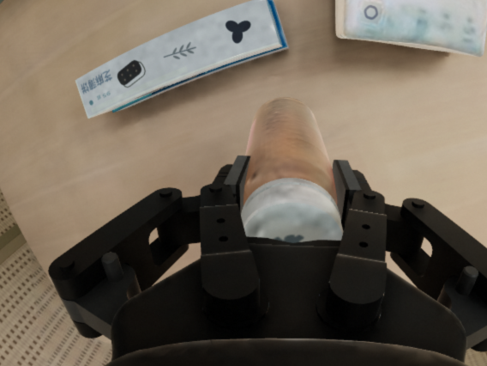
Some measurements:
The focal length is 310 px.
(1) To aim straight at the white cookie box at (166, 60), how far up or down in the gripper's frame should the gripper travel?
Solution: 5.7cm up
(2) does the gripper need to shift right to line up with the white tissue pack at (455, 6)
Solution: yes
(3) The white cookie box at (166, 60) left of the gripper?
Solution: yes
